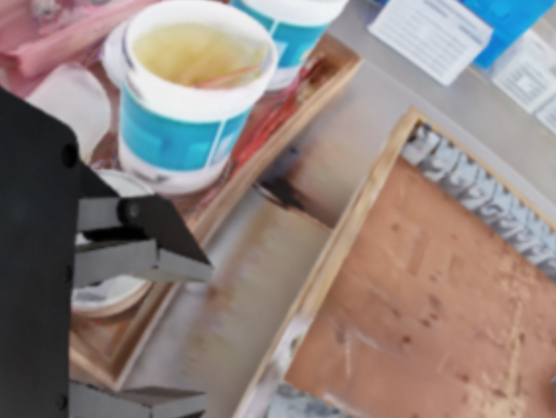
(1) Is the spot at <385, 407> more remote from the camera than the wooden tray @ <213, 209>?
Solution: No.
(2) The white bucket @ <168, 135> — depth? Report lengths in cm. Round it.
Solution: Around 34cm.
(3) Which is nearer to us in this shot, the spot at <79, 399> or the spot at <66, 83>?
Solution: The spot at <79, 399>.
